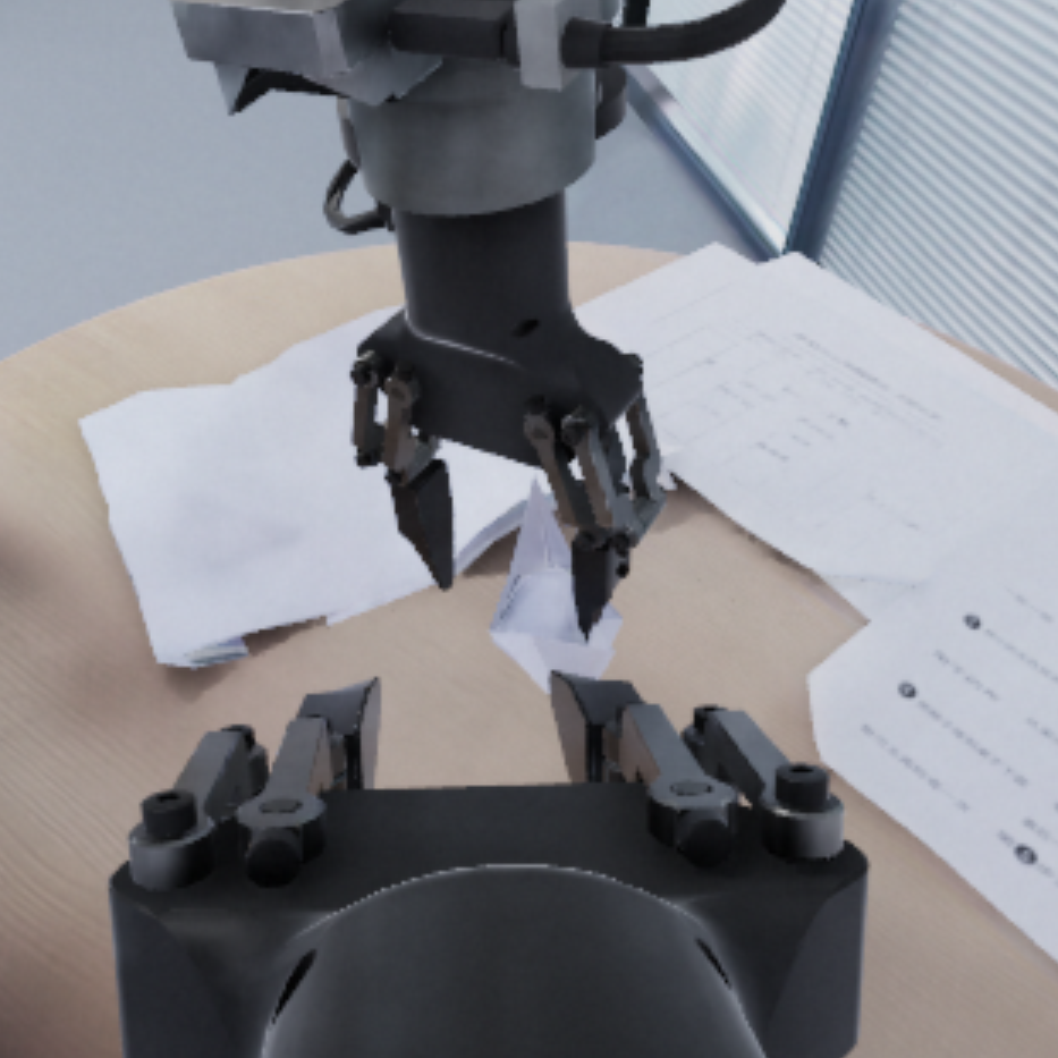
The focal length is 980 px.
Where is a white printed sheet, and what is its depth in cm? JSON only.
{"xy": [722, 355], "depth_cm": 62.8}
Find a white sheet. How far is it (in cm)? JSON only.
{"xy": [828, 290], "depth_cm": 68.1}
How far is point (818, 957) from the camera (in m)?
0.112
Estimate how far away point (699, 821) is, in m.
0.116
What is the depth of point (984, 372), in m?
0.622
